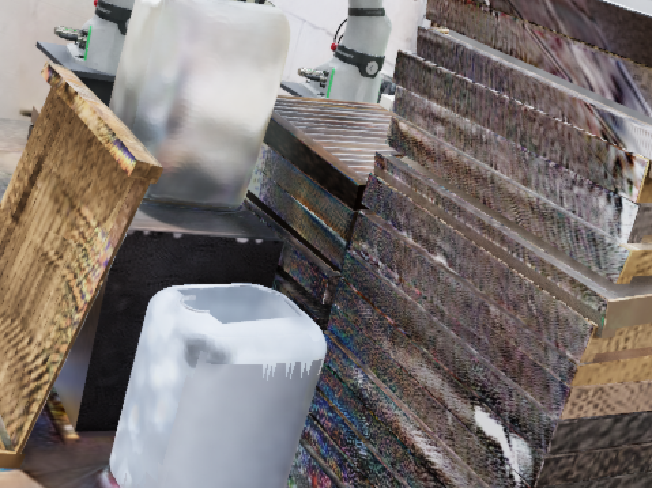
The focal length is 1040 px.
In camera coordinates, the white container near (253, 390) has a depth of 1.7 meters.
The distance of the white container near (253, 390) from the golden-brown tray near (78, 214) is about 0.5 meters.
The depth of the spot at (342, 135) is 2.1 meters.
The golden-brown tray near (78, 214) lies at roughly 1.8 meters from the camera.
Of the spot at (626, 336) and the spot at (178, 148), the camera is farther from the spot at (178, 148).
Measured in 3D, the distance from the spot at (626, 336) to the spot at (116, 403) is 1.0 meters.
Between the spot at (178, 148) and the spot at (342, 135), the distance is 0.4 meters.
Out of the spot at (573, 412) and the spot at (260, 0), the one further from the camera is the spot at (260, 0).
